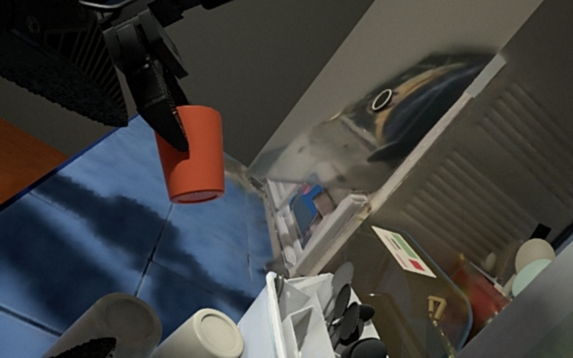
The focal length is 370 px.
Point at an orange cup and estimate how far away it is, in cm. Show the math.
Pixel: (195, 166)
Edges: (186, 105), (192, 203)
Span in pixels = sqrt((192 - 186)^2 + (203 - 105)^2) = 98 px
Physical span: about 10.1 cm
Distance = focal length * physical span / span in pixels = 370 * 10.1 / 98 = 38.1 cm
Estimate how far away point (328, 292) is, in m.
0.620
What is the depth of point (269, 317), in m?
0.529
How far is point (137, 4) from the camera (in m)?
0.403
